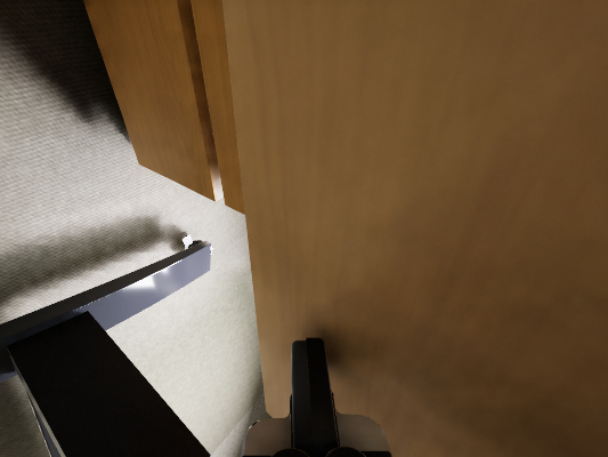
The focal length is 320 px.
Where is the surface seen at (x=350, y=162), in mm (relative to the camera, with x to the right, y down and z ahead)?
(10, -14, 69)

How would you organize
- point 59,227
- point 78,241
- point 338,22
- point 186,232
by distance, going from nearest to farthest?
point 338,22, point 59,227, point 78,241, point 186,232

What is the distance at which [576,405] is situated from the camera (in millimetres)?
63

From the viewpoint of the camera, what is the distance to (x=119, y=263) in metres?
0.63

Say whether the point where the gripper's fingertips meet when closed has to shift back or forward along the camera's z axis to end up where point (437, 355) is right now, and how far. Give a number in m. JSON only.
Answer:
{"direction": "back", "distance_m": 0.035}

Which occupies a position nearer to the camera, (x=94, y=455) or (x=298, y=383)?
(x=298, y=383)

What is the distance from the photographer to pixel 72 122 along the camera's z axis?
0.47m

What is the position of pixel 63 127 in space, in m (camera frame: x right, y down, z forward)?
(-0.362, -0.152, 0.463)

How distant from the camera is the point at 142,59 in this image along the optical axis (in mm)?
369

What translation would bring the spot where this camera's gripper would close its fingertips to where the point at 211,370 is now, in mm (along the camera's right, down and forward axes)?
(-317, 435, 960)

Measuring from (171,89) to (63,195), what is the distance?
29.3 centimetres

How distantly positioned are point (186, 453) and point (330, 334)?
33.8 cm

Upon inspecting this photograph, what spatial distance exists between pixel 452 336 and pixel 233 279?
3.109 feet

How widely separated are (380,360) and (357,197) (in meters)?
0.05

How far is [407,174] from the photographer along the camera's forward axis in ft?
0.20

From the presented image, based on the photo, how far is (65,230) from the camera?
1.705 ft

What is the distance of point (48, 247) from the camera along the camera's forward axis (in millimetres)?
507

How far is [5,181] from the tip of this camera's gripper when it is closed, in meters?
0.54

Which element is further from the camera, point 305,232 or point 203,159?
point 203,159

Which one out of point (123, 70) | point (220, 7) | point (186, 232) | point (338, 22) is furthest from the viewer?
point (186, 232)

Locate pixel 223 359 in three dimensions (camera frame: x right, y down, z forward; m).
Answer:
(-0.286, 0.456, 1.109)

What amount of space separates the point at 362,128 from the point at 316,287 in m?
0.05

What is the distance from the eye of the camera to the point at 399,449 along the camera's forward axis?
0.11 m

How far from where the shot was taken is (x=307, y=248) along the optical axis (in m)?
0.09

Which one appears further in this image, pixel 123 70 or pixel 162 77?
pixel 123 70

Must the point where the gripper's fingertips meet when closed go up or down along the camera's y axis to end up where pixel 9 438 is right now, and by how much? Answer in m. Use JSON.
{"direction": "down", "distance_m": 0.345}

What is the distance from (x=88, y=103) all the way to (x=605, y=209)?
604 millimetres
